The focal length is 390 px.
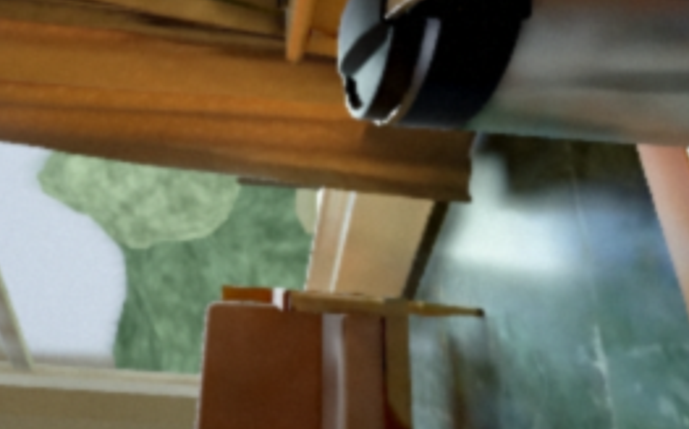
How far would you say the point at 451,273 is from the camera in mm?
1542

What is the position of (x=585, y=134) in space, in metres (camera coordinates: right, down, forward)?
(0.121, -0.046, 0.242)

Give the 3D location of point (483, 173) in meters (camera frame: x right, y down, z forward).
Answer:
(0.395, -0.144, 1.366)

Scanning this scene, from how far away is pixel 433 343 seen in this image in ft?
5.460

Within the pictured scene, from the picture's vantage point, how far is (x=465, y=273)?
1.461 metres

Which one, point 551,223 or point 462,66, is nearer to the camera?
point 462,66

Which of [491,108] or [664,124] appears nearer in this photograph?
[491,108]

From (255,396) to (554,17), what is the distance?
148.5 centimetres

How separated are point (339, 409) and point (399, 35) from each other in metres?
1.250

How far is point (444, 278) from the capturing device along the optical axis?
1.596 m

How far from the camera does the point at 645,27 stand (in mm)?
195

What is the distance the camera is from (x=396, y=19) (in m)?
0.171

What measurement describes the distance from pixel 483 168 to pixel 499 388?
641 millimetres

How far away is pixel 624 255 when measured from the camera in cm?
92.0

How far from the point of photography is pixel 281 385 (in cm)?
143.6

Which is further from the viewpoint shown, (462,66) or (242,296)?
(242,296)

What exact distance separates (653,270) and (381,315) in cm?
62.3
